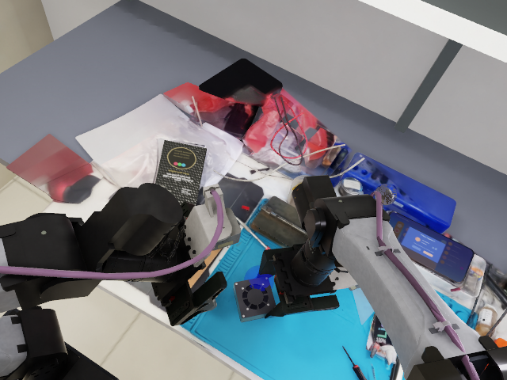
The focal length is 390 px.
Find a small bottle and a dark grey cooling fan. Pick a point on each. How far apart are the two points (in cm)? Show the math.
Small bottle: pixel (486, 314), depth ≈ 75.9 cm
Dark grey cooling fan: pixel (253, 289), depth ≈ 66.5 cm
Difference across the image ≈ 46.0 cm
Depth difference = 75.9 − 66.5 = 9.4 cm
Distance = √(difference across the image² + depth difference²) = √(46.0² + 9.4²) = 47.0 cm
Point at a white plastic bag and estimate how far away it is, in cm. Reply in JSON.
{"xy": [125, 140], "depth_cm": 86.7}
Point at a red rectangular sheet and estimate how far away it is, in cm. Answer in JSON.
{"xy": [37, 162], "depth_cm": 83.8}
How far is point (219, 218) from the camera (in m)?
0.42
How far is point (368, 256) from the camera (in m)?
0.41
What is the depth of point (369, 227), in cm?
43.9
